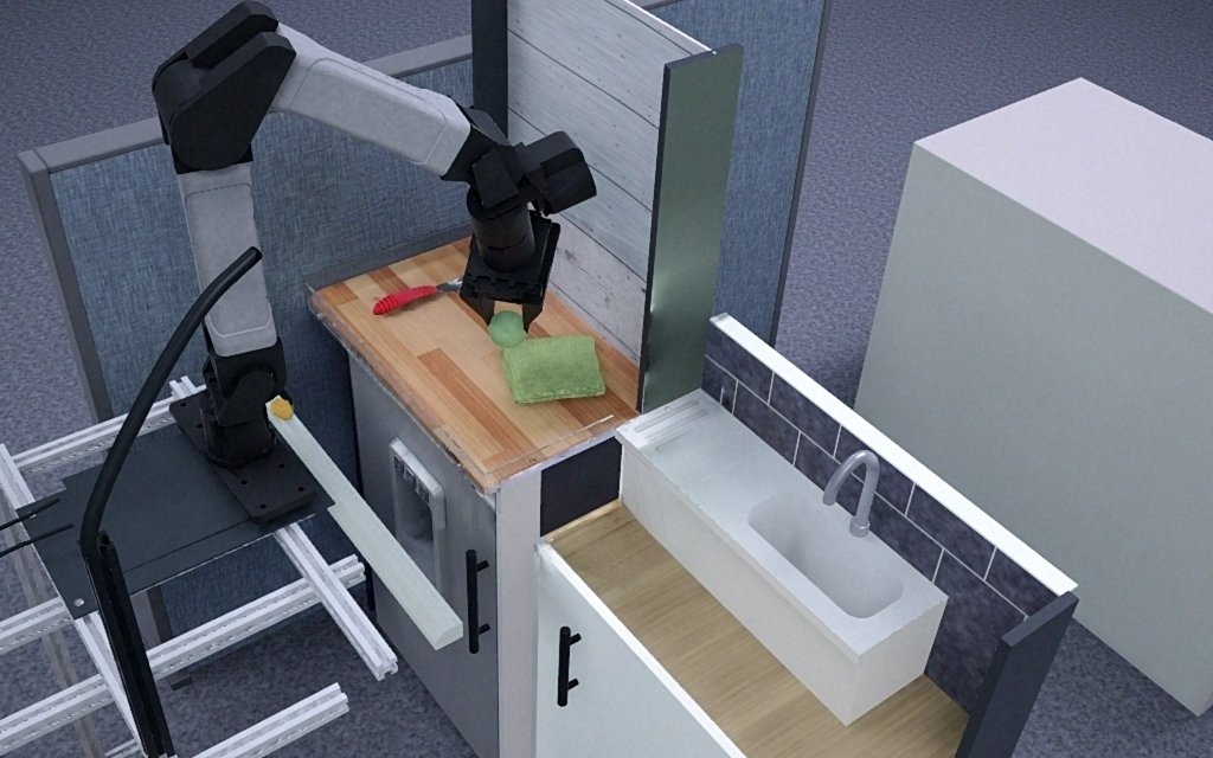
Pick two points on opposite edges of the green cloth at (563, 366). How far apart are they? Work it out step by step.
Actual size ≈ 10.7 cm
Edges: (504, 373), (599, 363)
Apparent size = √((599 - 504)² + (373 - 363)²) = 96 px
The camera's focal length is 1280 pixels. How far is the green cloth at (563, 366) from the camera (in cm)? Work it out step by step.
Depth = focal length · actual size / apparent size = 1280 · 10.7 / 96 = 142.7 cm
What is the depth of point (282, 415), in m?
1.342
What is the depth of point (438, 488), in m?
1.456
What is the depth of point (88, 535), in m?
0.858
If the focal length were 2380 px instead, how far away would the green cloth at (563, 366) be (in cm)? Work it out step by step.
Depth = focal length · actual size / apparent size = 2380 · 10.7 / 96 = 265.3 cm
